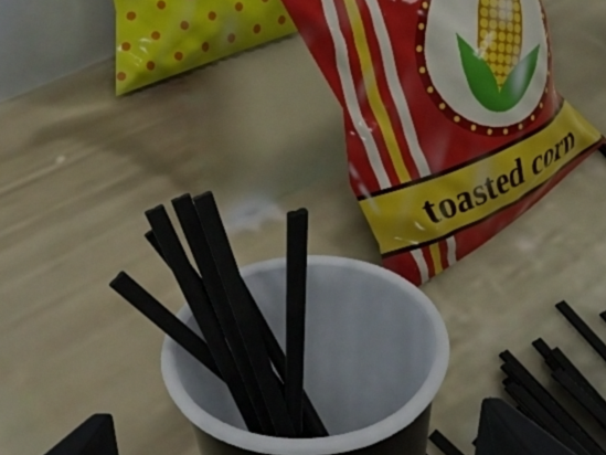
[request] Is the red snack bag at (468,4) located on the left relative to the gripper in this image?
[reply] No
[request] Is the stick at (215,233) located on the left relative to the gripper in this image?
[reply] Yes
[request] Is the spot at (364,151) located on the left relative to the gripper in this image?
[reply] No
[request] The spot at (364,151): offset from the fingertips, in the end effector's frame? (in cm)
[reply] 2.9 to the right, 1.3 down, 16.8 forward
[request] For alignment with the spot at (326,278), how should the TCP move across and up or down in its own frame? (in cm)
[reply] 0.9 to the right, 2.1 down
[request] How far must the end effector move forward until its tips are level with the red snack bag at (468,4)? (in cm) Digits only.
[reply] 18.1
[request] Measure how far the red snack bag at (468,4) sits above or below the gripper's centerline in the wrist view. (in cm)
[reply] 4.2 up
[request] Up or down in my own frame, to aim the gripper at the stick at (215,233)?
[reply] up
